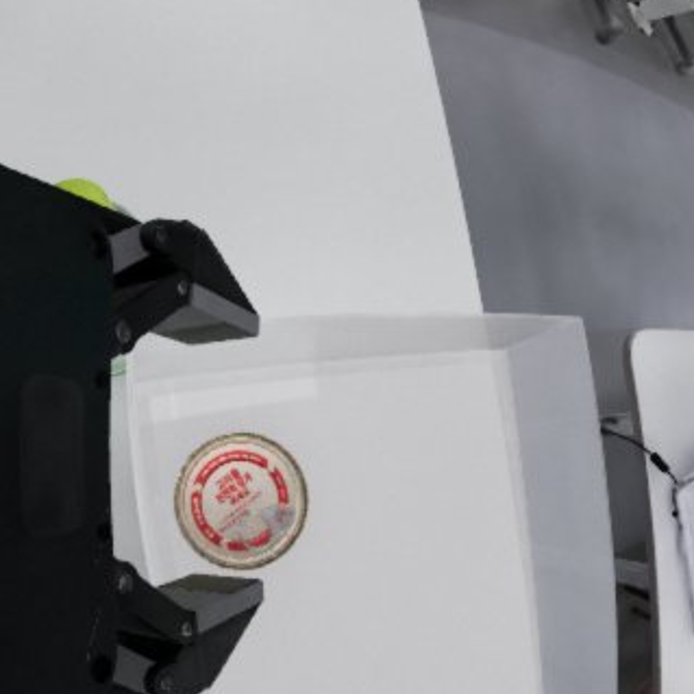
The camera is separated from the round can @ (214, 492) by 27 centimeters.
The spot at (240, 492) has a depth from the camera of 27 centimeters.
Between the spot at (303, 103) and the spot at (240, 444), the one lying at greater depth is the spot at (303, 103).
Out of the spot at (631, 597) and the spot at (242, 270), the one further from the camera is the spot at (631, 597).
